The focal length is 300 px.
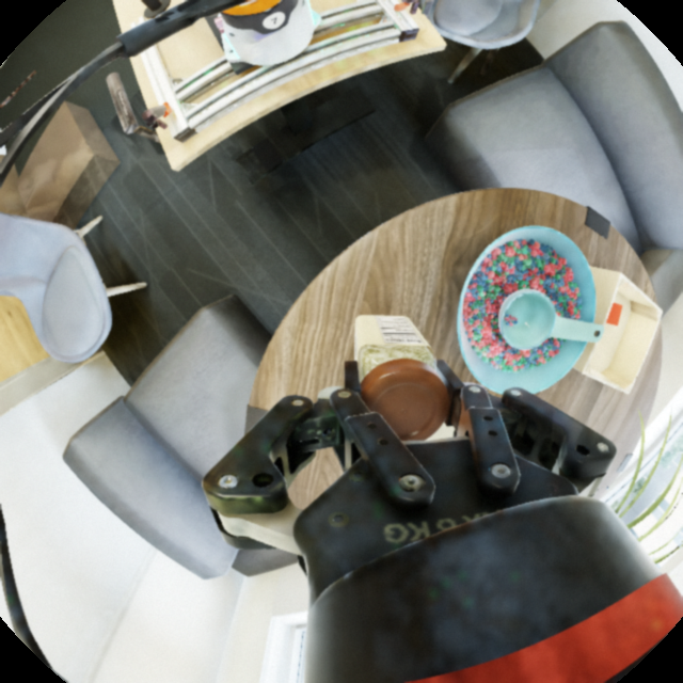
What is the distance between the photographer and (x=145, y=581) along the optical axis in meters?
0.869

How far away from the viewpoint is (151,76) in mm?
353

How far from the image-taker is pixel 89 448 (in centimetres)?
86.3

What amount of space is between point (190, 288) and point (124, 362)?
0.697 metres

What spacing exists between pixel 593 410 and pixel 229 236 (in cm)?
144.0

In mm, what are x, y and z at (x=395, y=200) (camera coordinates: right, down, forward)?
(238, -624, 1220)

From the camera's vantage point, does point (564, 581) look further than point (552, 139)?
No

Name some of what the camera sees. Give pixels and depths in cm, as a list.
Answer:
- teal measuring scoop [537, 315]: 27.1 cm
- blue bowl [578, 266]: 24.2 cm
- chair [38, 260]: 87.5 cm

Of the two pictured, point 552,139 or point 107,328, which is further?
point 107,328

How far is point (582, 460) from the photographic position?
70mm

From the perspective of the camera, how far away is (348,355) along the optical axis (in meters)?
0.339

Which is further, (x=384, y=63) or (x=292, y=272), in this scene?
(x=292, y=272)

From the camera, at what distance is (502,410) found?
0.374ft

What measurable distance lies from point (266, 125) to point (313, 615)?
60.71 inches

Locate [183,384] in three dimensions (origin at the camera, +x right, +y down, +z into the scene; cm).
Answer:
(-61.9, 16.9, 106.2)

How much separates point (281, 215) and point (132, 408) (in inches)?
43.43

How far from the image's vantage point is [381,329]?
189 millimetres

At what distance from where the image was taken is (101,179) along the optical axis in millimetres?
1131
